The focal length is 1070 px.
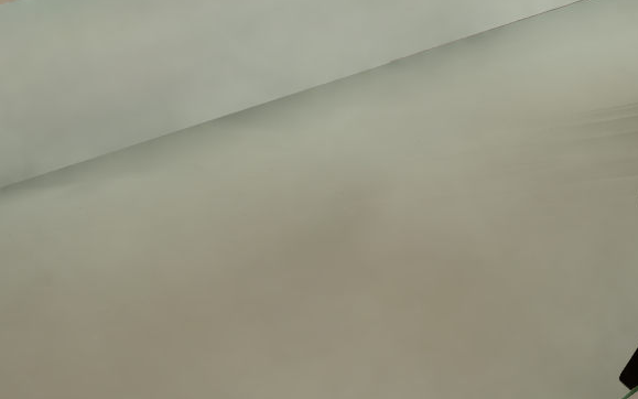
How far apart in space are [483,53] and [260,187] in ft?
0.500

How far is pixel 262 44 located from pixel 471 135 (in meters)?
0.138

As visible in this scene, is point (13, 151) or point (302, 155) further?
point (13, 151)

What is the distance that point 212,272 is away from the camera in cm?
50.6

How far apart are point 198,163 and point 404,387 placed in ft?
0.730

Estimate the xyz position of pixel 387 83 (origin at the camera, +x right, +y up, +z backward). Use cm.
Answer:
(3.9, 6.6, -60.2)

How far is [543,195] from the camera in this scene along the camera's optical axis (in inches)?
18.95

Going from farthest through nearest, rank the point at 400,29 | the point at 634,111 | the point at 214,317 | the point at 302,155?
1. the point at 400,29
2. the point at 302,155
3. the point at 634,111
4. the point at 214,317

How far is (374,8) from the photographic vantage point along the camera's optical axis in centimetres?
60.1

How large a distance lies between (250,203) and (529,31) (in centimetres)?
19.4

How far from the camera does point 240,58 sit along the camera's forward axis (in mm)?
606

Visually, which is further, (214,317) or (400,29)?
(400,29)

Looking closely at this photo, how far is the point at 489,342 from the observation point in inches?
16.45

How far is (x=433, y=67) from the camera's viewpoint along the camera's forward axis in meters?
0.602

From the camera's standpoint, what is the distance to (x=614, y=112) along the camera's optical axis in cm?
51.8

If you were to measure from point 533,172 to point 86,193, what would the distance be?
0.249 m

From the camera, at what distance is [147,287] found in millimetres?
511

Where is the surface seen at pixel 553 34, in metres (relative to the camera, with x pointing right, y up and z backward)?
(0.133, 0.093, -0.595)

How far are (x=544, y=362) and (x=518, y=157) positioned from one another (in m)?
0.138

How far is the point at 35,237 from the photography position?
574 mm

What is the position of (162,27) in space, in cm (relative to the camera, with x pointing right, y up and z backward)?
(-8.5, 9.4, -58.9)

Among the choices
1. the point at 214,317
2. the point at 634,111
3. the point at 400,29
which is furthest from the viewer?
the point at 400,29
